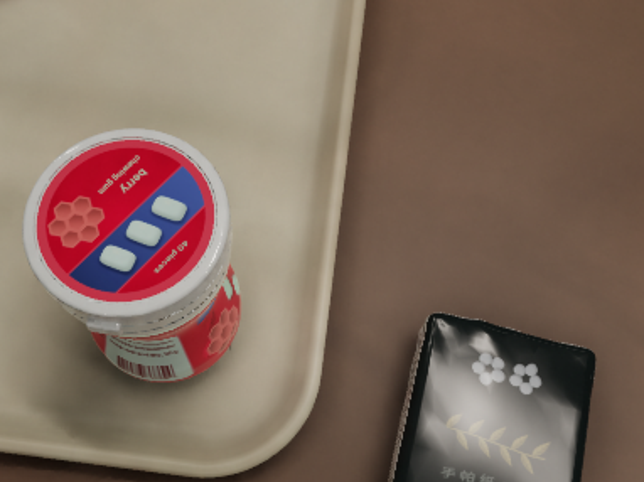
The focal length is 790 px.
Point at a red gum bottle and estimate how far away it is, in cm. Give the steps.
Pixel: (204, 339)
Edges: (116, 367), (241, 306)
Size in the image = sqrt((241 - 116)^2 + (367 - 306)^2) = 139 px
Actual size ≈ 4.5 cm
Depth = focal length * actual size / size in the image = 790 * 4.5 / 139 = 25.6 cm
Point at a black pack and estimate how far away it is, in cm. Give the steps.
Pixel: (513, 430)
Edges: (398, 431), (583, 470)
Size in the image = sqrt((583 - 398)^2 + (470 - 431)^2) = 189 px
Actual size ≈ 5.6 cm
Depth = focal length * actual size / size in the image = 790 * 5.6 / 189 = 23.4 cm
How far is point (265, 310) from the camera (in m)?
0.28
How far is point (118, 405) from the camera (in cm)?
27.3
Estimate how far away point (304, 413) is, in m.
0.26
